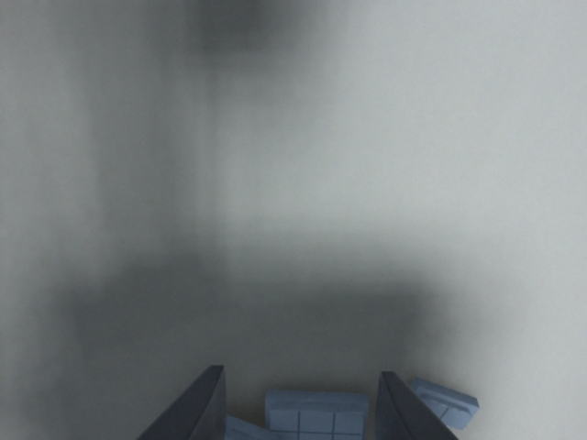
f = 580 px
Q1. Can you tell me which is farther away, point (289, 423) or point (219, 377)?
A1. point (289, 423)

Q2. Now find how far point (437, 431) is from point (342, 422).
A2. 5.1 cm

Q3. Distance of point (203, 429) from the lens?
A3. 9.0 cm

Q4. Point (223, 434) farther than point (437, 431) by?
A4. 2.8 cm

Q5. is point (171, 430) closer than 5 cm to the camera
Return a boolean.
A5. false

